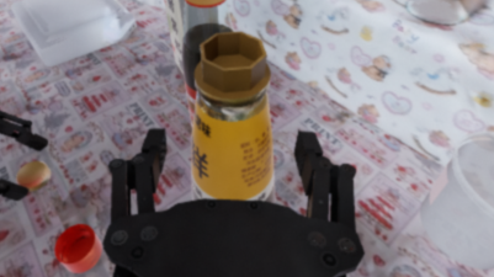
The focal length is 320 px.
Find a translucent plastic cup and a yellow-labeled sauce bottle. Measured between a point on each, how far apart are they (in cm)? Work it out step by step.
Translucent plastic cup: at (479, 208), depth ≈ 26.2 cm
Yellow-labeled sauce bottle: at (237, 158), depth ≈ 15.4 cm
Gap across the image ≈ 21.4 cm
Depth gap = 26.2 - 15.4 = 10.8 cm
Straight-line distance = √(gap across the image² + depth gap²) = √(21.4² + 10.8²) = 24.0 cm
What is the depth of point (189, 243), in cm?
11.0
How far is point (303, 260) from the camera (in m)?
0.106
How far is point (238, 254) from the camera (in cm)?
10.7
